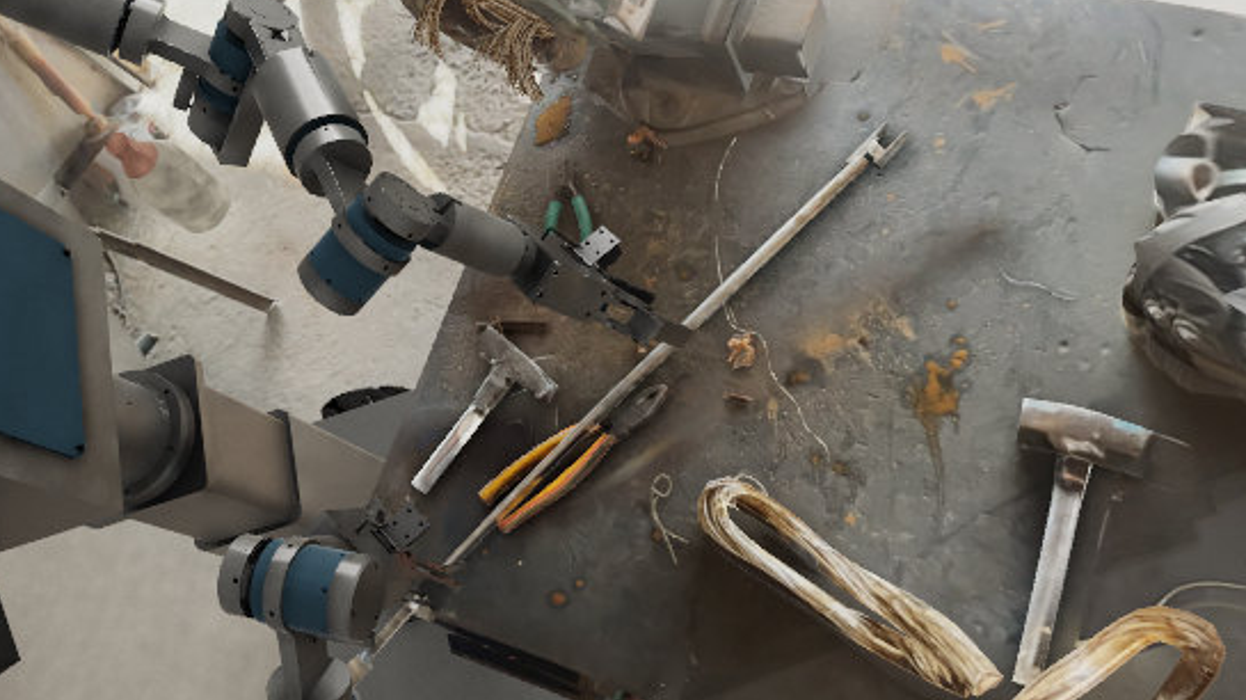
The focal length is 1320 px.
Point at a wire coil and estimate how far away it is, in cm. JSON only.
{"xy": [936, 653], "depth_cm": 112.0}
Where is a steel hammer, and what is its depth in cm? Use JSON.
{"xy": [1121, 454], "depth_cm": 113.1}
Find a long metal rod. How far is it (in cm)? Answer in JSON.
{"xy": [735, 284], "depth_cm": 131.9}
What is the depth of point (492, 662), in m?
1.312
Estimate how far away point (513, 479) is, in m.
1.339
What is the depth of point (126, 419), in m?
1.255
